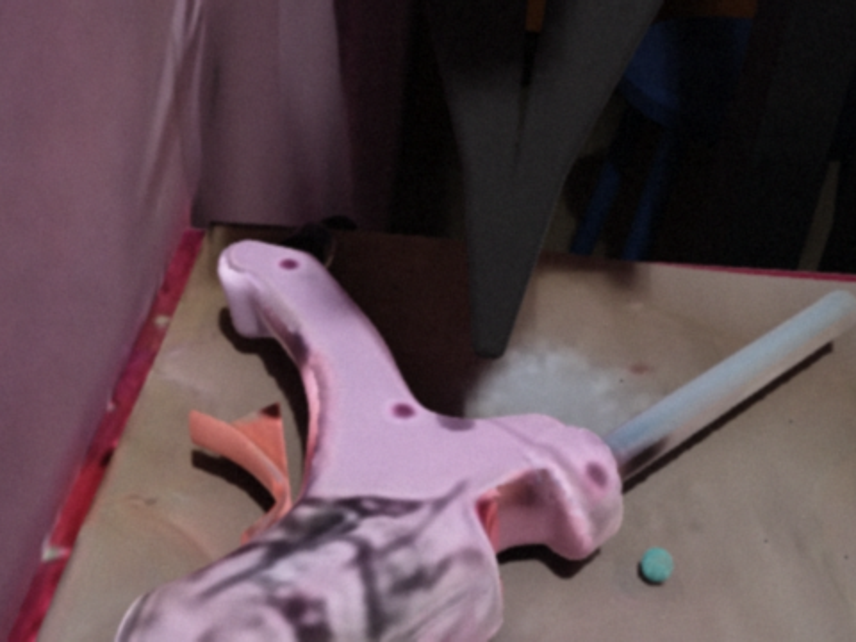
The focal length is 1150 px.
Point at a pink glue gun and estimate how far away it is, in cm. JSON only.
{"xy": [323, 560], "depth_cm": 18.9}
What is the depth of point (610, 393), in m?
0.277
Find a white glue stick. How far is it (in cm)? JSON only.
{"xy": [692, 412], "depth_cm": 24.2}
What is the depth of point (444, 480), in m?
0.206
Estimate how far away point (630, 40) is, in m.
0.164
